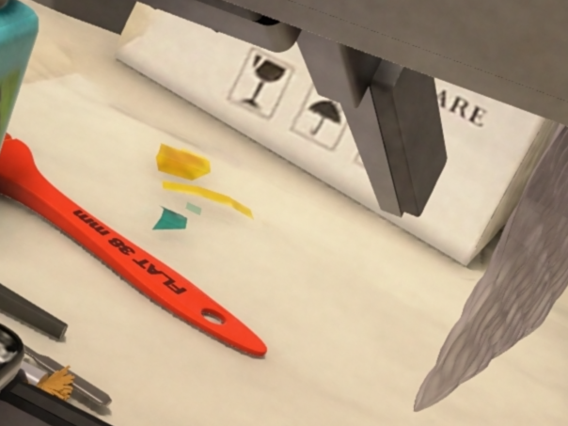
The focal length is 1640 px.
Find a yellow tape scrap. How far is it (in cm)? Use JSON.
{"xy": [180, 166], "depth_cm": 64.1}
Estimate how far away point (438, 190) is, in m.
0.683
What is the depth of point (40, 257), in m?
0.541
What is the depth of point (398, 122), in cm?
22.1
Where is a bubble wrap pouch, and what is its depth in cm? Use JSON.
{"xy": [501, 309], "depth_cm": 35.4}
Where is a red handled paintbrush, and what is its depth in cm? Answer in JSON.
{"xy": [19, 185], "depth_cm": 56.2}
